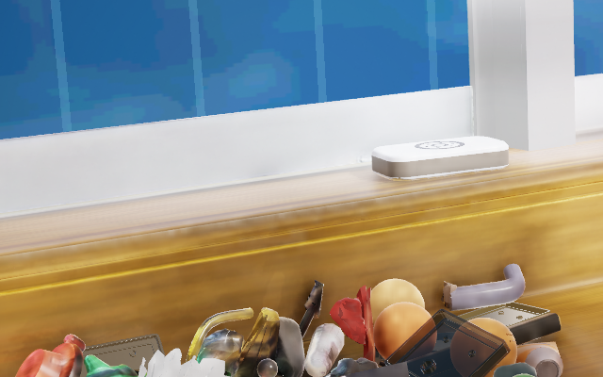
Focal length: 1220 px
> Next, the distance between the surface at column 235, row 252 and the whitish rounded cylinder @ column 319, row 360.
From the surface at column 235, row 252 to the whitish rounded cylinder @ column 319, row 360 it is 92 millimeters.
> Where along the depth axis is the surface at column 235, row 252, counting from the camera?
The surface at column 235, row 252 sits 767 millimeters from the camera.
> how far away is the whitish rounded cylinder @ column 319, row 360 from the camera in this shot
The whitish rounded cylinder @ column 319, row 360 is at a depth of 723 millimeters.
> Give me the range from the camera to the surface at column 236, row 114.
The image puts the surface at column 236, row 114 at a depth of 882 millimeters.
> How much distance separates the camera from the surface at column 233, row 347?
The surface at column 233, row 347 lies at roughly 700 millimeters from the camera.
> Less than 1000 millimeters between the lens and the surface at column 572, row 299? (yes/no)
Yes
